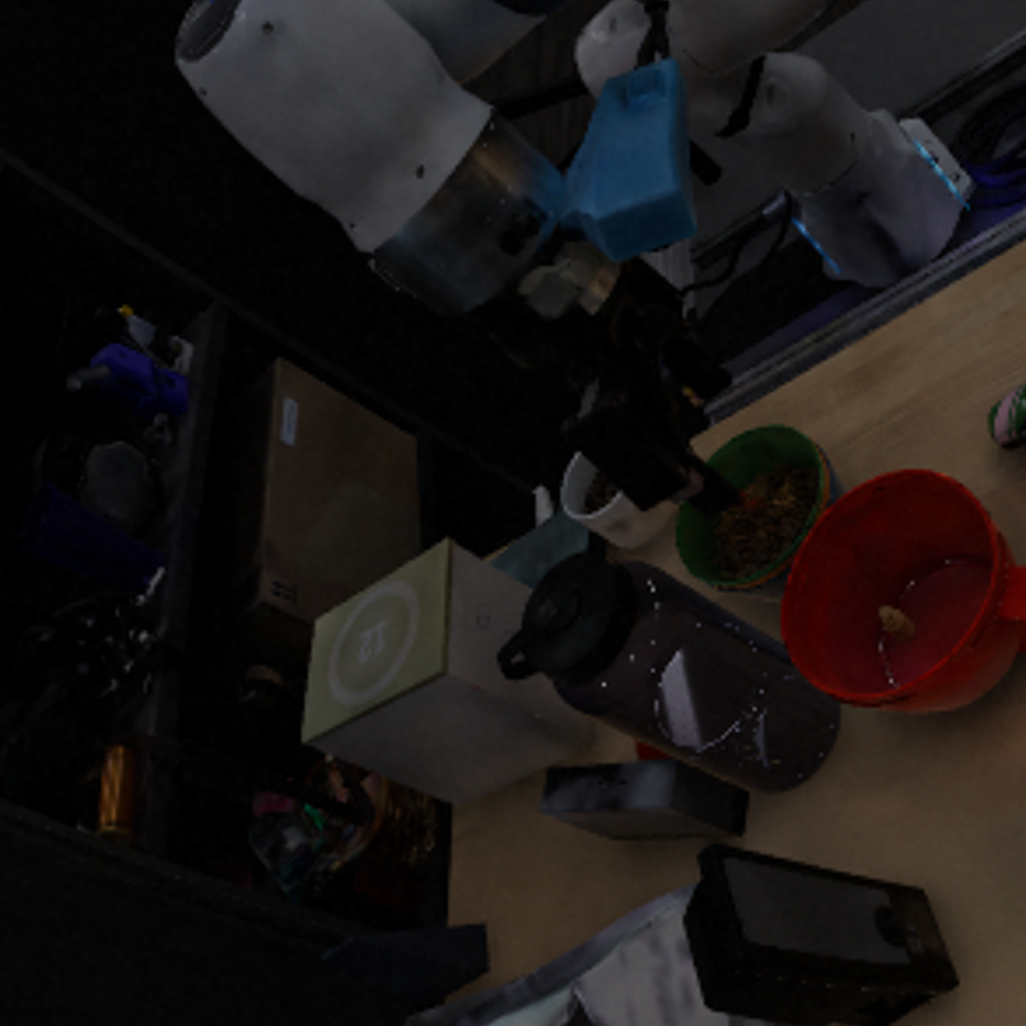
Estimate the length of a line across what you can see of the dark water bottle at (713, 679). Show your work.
Actual span ~ 8.7 cm
Opposite edges: (672, 755), (745, 622)
Span in the image = sqrt((745 - 672)**2 + (755 - 622)**2) = 152 px
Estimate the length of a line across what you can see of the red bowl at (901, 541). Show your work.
Actual span ~ 12.6 cm
Opposite edges: (840, 700), (997, 525)
Span in the image = sqrt((997 - 840)**2 + (700 - 525)**2) = 235 px
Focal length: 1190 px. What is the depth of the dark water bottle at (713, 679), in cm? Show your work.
Depth = focal length * actual span / span in the image = 1190 * 8.7 / 152 = 68.1 cm
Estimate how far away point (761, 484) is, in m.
0.827
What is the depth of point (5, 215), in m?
1.496
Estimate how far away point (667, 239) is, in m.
0.476
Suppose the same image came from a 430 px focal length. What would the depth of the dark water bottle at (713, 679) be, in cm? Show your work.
Depth = focal length * actual span / span in the image = 430 * 8.7 / 152 = 24.6 cm
